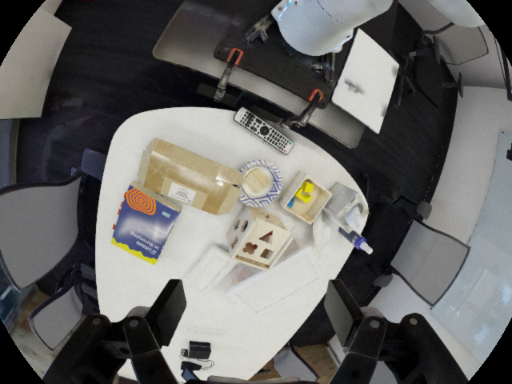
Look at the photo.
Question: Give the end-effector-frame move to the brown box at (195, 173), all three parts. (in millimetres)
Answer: 163 left, 45 up, 408 forward

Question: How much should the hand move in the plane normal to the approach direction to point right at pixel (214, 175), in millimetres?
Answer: 114 left, 37 up

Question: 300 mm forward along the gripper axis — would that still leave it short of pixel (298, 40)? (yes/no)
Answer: No.

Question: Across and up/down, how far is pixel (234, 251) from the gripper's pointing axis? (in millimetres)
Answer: 63 left, 180 down

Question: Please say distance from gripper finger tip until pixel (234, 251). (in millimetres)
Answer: 447

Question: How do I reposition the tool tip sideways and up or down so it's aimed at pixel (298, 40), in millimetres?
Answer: 89 right, 335 up

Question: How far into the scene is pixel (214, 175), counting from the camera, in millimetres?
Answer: 525

